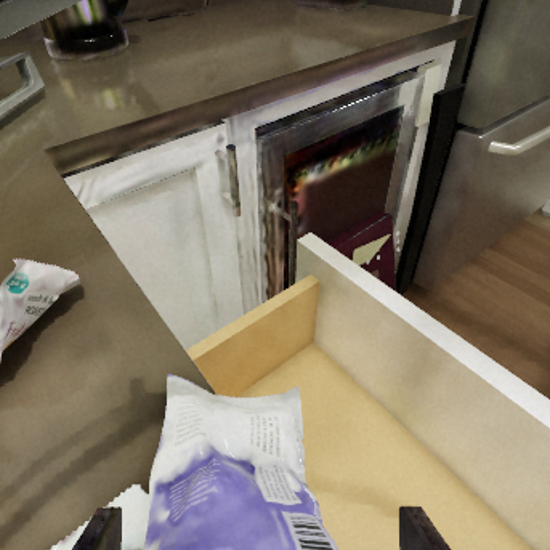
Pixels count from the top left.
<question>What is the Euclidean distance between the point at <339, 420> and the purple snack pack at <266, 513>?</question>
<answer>9.9 inches</answer>
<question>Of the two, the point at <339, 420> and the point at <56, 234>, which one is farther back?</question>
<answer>The point at <339, 420></answer>
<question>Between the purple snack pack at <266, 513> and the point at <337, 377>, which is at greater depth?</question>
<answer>The point at <337, 377></answer>
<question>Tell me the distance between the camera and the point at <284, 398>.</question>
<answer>8.9 inches</answer>
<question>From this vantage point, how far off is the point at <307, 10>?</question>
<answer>38.1 inches</answer>
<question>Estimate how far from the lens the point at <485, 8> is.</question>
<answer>34.0 inches</answer>
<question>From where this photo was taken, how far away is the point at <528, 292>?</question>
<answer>59.7 inches</answer>
